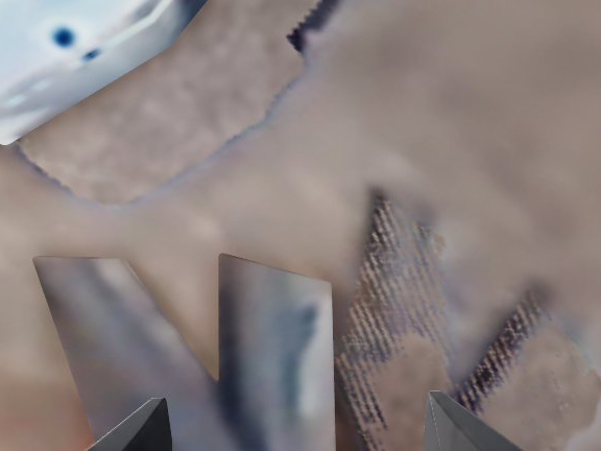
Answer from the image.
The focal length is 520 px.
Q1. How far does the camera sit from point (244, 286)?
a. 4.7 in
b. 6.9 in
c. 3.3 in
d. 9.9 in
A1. b

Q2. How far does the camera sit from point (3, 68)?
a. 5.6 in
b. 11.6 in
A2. a

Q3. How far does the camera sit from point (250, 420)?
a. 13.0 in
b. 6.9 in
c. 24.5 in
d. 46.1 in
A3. b

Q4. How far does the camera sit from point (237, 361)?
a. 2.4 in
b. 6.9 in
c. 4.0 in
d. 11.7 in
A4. b

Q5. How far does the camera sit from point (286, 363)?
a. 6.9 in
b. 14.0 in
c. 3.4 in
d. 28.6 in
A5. a

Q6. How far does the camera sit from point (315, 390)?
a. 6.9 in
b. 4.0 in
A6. a

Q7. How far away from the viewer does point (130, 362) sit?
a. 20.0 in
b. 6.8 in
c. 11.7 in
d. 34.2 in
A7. b

